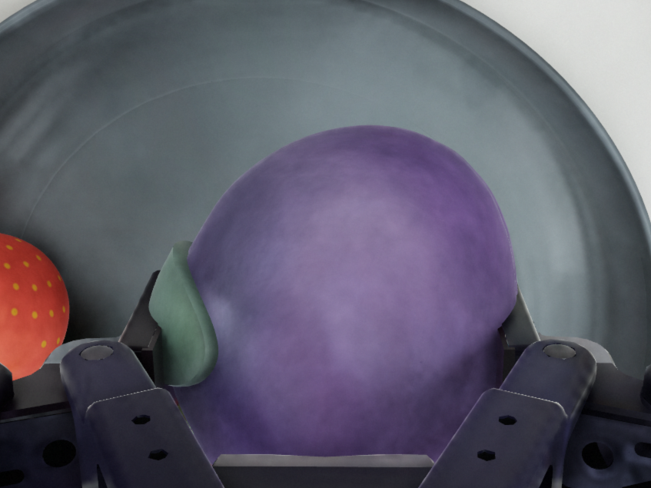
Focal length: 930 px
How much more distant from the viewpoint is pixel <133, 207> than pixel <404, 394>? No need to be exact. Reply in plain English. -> Around 0.15 m, I think.
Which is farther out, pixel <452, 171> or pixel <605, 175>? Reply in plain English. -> Pixel <605, 175>, I'd say.
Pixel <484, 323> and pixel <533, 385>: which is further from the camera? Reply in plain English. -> Pixel <484, 323> is the farther one.
